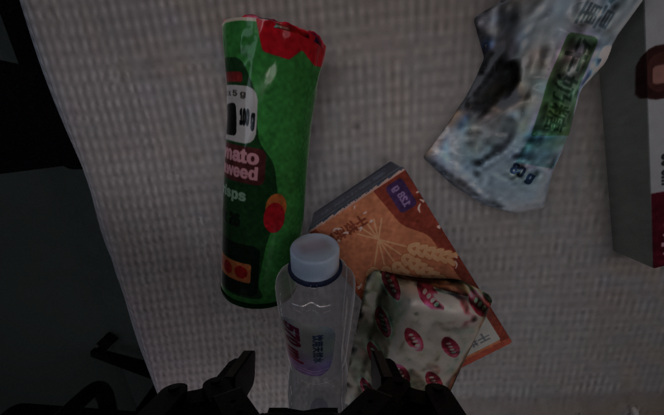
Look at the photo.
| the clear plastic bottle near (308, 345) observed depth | 190 mm |
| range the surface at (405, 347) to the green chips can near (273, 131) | 193 mm |
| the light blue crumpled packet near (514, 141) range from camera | 210 mm |
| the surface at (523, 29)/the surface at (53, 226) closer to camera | the surface at (523, 29) |
